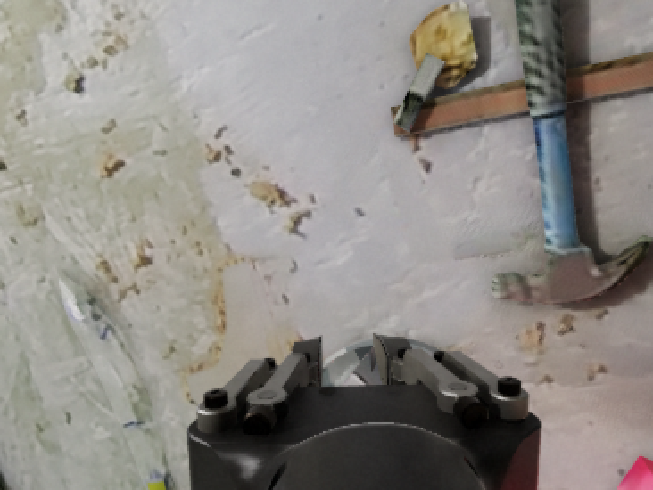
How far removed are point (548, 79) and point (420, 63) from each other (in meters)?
0.096

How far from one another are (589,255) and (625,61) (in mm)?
136

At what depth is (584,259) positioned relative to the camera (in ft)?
1.033

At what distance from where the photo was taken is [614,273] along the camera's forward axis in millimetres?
311

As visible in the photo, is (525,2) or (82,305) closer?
(525,2)

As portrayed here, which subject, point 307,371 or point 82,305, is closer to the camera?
point 307,371

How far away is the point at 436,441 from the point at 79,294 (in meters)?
0.487

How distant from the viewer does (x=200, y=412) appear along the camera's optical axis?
0.113 meters

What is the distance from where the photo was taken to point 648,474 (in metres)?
0.315

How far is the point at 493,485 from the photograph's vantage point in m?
0.098

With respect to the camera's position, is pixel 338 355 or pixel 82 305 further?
pixel 82 305

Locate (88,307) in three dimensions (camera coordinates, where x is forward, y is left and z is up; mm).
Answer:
(480, 245, -68)

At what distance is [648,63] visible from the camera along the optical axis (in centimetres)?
31.0

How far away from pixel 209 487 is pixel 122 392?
1.437 ft

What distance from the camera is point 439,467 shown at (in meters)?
0.076

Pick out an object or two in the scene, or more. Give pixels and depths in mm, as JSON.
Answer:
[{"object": "yellow scrap", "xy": [438, 32], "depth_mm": 348}, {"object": "long clear plastic wrapper", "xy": [99, 341], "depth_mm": 487}]

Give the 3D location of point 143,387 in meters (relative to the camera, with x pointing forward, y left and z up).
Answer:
(0.483, 0.192, -0.155)

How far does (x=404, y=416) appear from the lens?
0.119 metres
